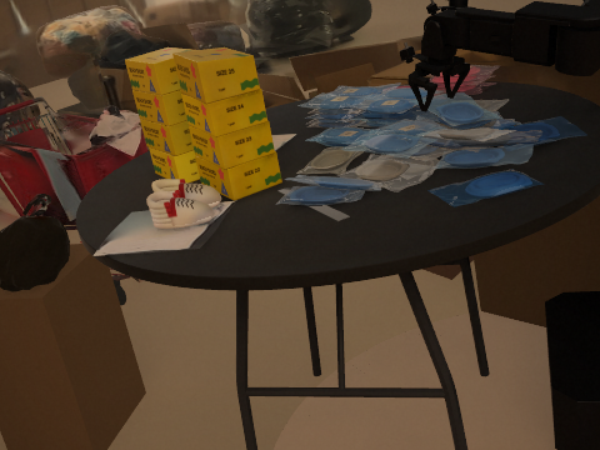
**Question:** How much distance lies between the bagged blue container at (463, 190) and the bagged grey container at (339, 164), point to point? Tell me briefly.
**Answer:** Just about 0.40 m.

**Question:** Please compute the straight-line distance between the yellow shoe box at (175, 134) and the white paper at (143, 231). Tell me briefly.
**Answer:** Approximately 0.35 m.

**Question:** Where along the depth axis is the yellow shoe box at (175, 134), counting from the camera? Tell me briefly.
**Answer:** Around 2.02 m.

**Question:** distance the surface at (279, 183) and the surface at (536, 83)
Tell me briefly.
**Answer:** Close to 1.07 m.

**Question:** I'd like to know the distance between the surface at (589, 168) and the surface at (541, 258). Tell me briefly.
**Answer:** Estimated: 1.14 m.

